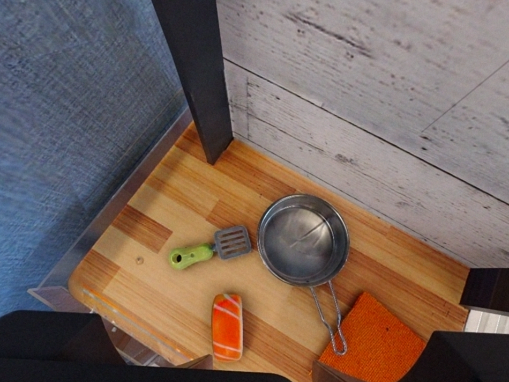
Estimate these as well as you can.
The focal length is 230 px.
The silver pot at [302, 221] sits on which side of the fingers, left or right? Right.
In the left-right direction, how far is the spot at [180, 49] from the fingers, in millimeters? 51 mm left.
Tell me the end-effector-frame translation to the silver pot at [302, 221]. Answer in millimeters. 43 mm right, 32 mm up and 160 mm forward.
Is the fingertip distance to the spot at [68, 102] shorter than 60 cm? Yes.
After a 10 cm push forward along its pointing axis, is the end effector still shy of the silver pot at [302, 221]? Yes.
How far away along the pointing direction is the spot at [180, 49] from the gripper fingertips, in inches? 2.1 in.
